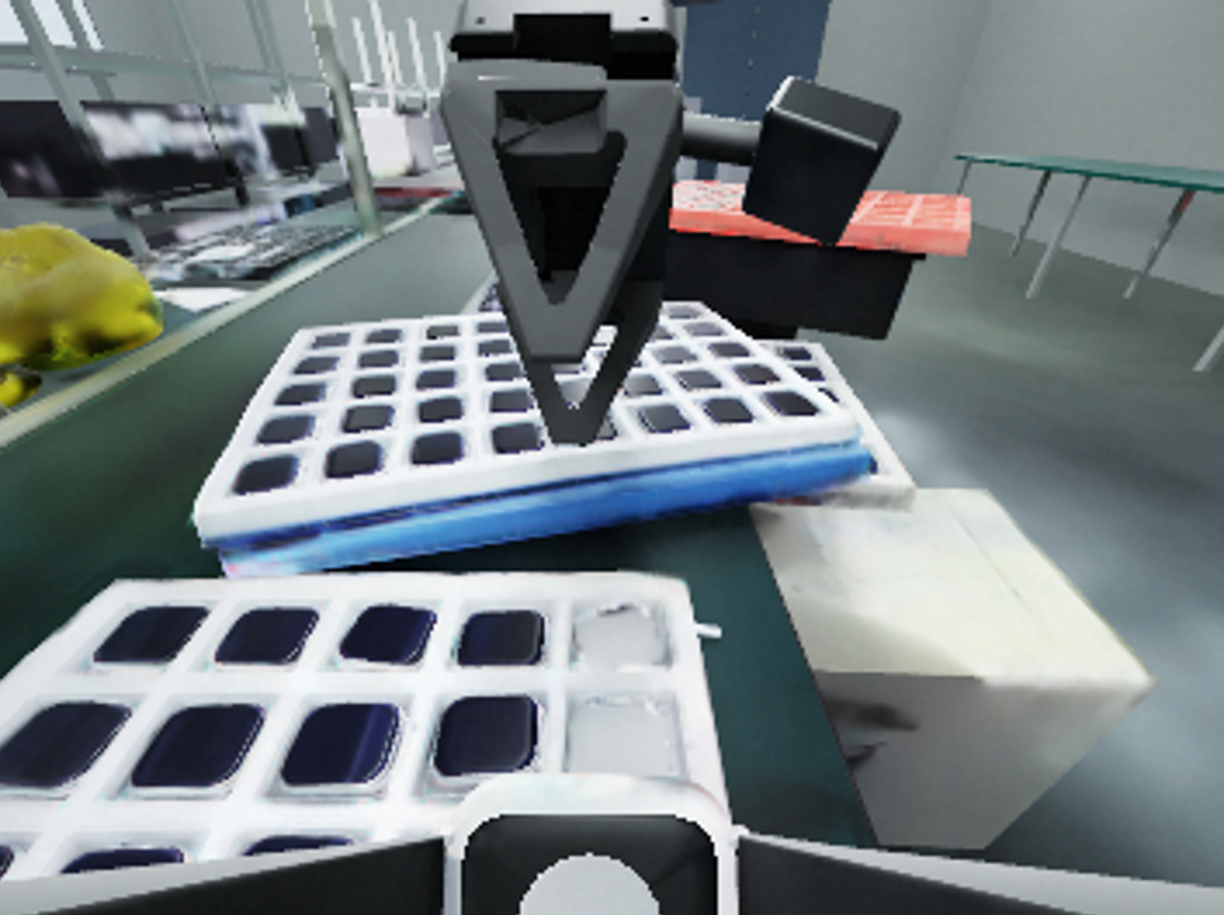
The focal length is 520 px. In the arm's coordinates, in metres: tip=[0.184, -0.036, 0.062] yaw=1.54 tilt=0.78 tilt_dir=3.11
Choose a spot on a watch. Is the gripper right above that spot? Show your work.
Watch: pixel (67, 736)
Going straight down, the gripper lands: below the picture
Gap right in the picture ≈ -0.225 m
Gap up in the picture ≈ 0.084 m
Picture right, in the arm's axes = (cos(yaw), sin(yaw)) = (cos(1.54), sin(1.54)) = (0.031, 1.000)
Picture up, in the arm's axes = (-sin(yaw), cos(yaw)) = (-1.000, 0.031)
Move = gap right × picture right + gap up × picture up = -0.225 × (0.031, 1.000) + 0.084 × (-1.000, 0.031) = (-0.091, -0.222) m
Target = tip + move = (0.184, -0.036) + (-0.091, -0.222) = (0.093, -0.258) m
Distance to move = √((-0.091)² + (-0.222)²) = 0.240 m
Lined up (within 0.02 m)? 0.240 ≥ 0.02, so no
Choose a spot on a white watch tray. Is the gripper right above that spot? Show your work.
White watch tray: pixel (622, 708)
Going straight down, the gripper lands: below the picture
Gap right in the picture ≈ 0.010 m
Gap up in the picture ≈ 0.108 m
Picture right, in the arm's axes = (cos(yaw), sin(yaw)) = (cos(1.54), sin(1.54)) = (0.031, 1.000)
Picture up, in the arm's axes = (-sin(yaw), cos(yaw)) = (-1.000, 0.031)
Move = gap right × picture right + gap up × picture up = 0.010 × (0.031, 1.000) + 0.108 × (-1.000, 0.031) = (-0.108, 0.013) m
Target = tip + move = (0.184, -0.036) + (-0.108, 0.013) = (0.076, -0.023) m
Distance to move = √((-0.108)² + 0.013²) = 0.109 m
Lined up (within 0.02 m)? 0.109 ≥ 0.02, so no
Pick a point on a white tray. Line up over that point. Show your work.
White tray: pixel (254, 521)
Going straight down, the gripper lands: below the picture
Gap right in the picture ≈ -0.218 m
Gap up in the picture ≈ 0.220 m
Picture right, in the arm's axes = (cos(yaw), sin(yaw)) = (cos(1.54), sin(1.54)) = (0.031, 1.000)
Picture up, in the arm's axes = (-sin(yaw), cos(yaw)) = (-1.000, 0.031)
Move = gap right × picture right + gap up × picture up = -0.218 × (0.031, 1.000) + 0.220 × (-1.000, 0.031) = (-0.227, -0.211) m
Target = tip + move = (0.184, -0.036) + (-0.227, -0.211) = (-0.043, -0.247) m
Distance to move = √((-0.227)² + (-0.211)²) = 0.310 m
Lined up before moving (within 0.02 m)? 0.310 ≥ 0.02, so no
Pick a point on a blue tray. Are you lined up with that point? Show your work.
Blue tray: pixel (709, 486)
Going straight down, the gripper lands: below the picture
Gap right in the picture ≈ 0.078 m
Gap up in the picture ≈ 0.285 m
Picture right, in the arm's axes = (cos(yaw), sin(yaw)) = (cos(1.54), sin(1.54)) = (0.031, 1.000)
Picture up, in the arm's axes = (-sin(yaw), cos(yaw)) = (-1.000, 0.031)
Move = gap right × picture right + gap up × picture up = 0.078 × (0.031, 1.000) + 0.285 × (-1.000, 0.031) = (-0.283, 0.087) m
Target = tip + move = (0.184, -0.036) + (-0.283, 0.087) = (-0.099, 0.051) m
Distance to move = √((-0.283)² + 0.087²) = 0.296 m
Lined up (within 0.02 m)? 0.296 ≥ 0.02, so no
